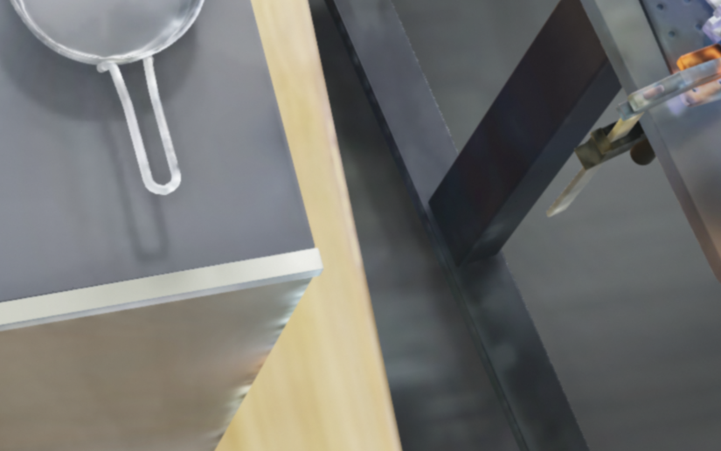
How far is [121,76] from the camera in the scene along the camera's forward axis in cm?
160.4

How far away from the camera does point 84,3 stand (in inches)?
64.58

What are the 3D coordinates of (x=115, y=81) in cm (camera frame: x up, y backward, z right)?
(8.3, -160.2, -14.1)

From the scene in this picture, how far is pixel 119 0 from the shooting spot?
5.399 ft

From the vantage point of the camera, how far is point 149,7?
5.406 ft

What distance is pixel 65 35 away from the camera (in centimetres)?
163.1

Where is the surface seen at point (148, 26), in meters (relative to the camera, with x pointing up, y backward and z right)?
(0.117, -1.643, -0.125)

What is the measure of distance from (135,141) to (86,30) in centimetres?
8.8

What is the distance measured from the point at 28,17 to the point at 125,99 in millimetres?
83

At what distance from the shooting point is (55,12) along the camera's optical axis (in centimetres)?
163.4

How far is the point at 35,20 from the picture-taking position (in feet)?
5.35

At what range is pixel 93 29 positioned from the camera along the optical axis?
1636mm

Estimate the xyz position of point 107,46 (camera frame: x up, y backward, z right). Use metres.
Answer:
(0.105, -1.634, -0.148)

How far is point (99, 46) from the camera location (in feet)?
5.36

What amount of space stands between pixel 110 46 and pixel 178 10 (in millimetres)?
48

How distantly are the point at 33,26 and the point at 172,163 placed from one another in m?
0.12

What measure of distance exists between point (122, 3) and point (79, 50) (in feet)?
0.13

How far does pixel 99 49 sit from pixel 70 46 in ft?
0.06
